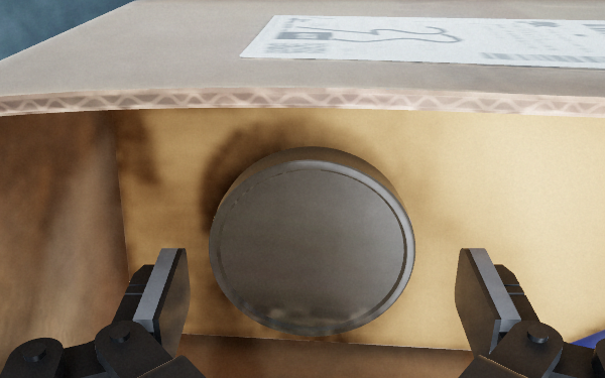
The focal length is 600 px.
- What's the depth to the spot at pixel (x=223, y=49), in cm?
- I'd estimate 14.2 centimeters.
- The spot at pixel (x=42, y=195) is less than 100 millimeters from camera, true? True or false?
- False.
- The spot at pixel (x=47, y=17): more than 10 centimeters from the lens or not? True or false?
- True.
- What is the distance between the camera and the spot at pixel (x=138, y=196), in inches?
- Maybe 8.4 inches.
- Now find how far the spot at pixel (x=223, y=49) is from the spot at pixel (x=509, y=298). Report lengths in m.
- Somewhere around 0.098 meters.
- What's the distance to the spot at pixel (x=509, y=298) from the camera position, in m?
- Roughly 0.158 meters from the viewpoint.
